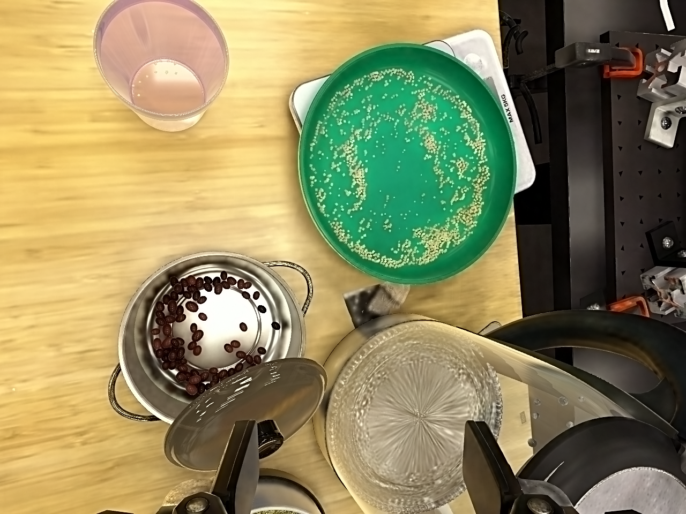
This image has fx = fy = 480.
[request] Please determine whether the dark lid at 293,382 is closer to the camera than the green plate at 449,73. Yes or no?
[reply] Yes
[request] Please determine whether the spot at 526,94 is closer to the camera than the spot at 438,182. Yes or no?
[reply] No
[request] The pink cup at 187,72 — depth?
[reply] About 35.7 cm
